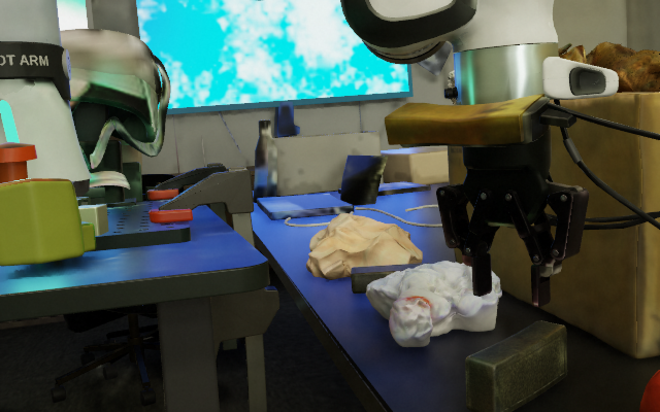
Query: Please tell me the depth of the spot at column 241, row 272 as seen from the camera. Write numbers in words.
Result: Fifty-two centimetres
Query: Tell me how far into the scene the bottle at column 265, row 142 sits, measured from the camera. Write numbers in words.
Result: Two hundred twenty-seven centimetres
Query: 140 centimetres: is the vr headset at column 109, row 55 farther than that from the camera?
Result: No
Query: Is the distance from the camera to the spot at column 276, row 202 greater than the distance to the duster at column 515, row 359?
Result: Yes
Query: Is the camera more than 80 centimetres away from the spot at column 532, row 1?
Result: No
